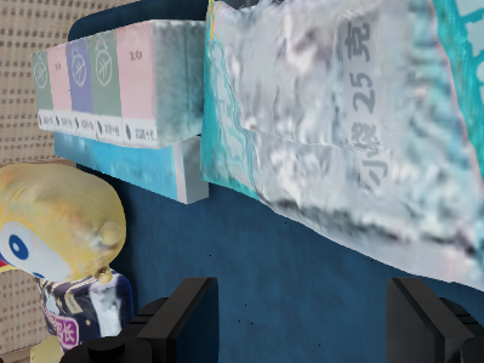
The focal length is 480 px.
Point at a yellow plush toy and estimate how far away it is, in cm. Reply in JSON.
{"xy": [69, 242], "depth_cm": 40.9}
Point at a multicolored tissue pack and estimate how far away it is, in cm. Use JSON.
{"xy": [92, 94], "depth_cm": 37.1}
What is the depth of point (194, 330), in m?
0.089
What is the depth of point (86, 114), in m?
0.391
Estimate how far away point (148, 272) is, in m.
0.437
